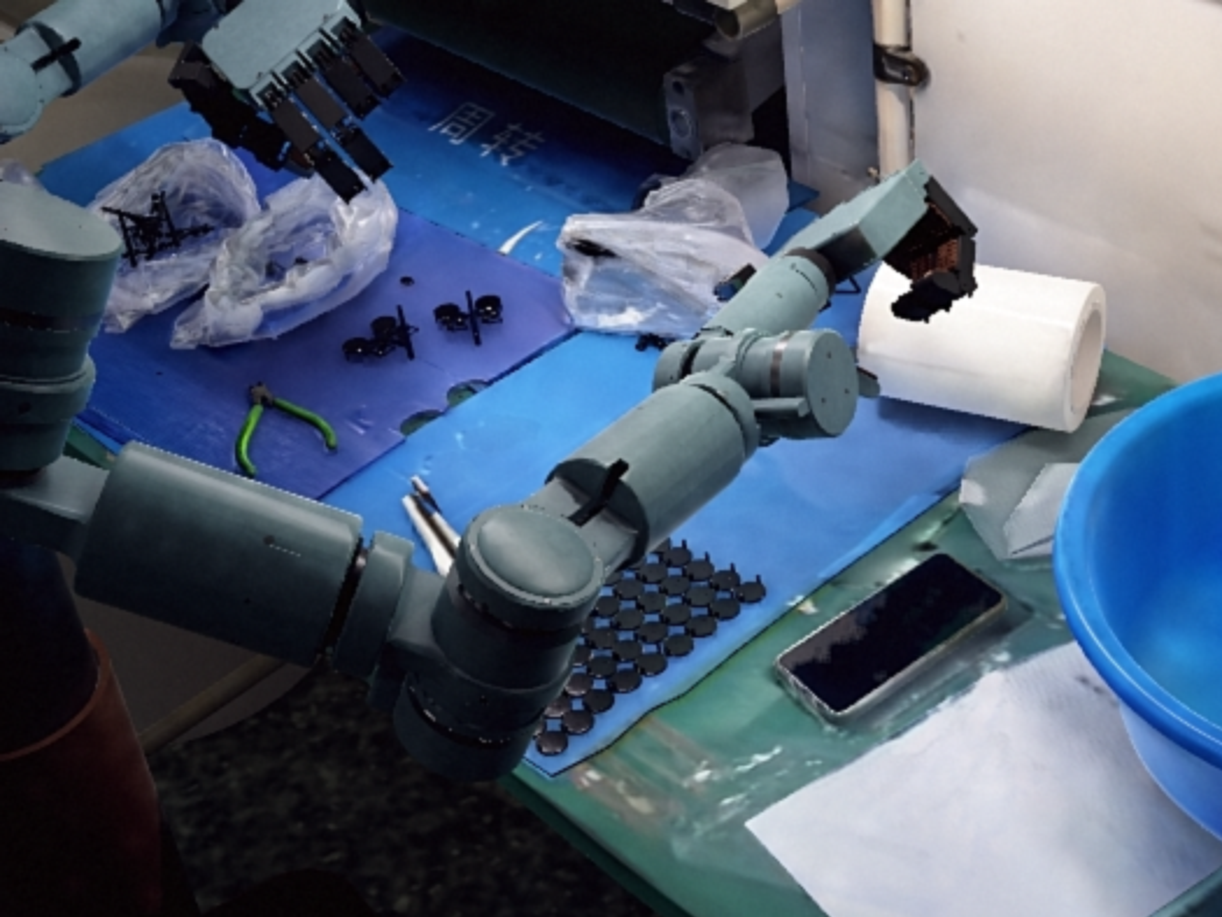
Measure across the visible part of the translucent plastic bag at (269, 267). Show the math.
Physical span ~ 21.2 cm
Endpoints: (177, 317), (393, 202)
Apparent span = sqrt((393 - 177)**2 + (317 - 202)**2) = 245 px
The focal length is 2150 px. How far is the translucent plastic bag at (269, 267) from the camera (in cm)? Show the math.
Depth = focal length * physical span / apparent span = 2150 * 21.2 / 245 = 186.0 cm
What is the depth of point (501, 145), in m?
2.059
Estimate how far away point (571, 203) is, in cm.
196.8
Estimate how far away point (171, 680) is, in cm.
268.7
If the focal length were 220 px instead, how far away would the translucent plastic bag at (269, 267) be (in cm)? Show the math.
Depth = focal length * physical span / apparent span = 220 * 21.2 / 245 = 19.0 cm
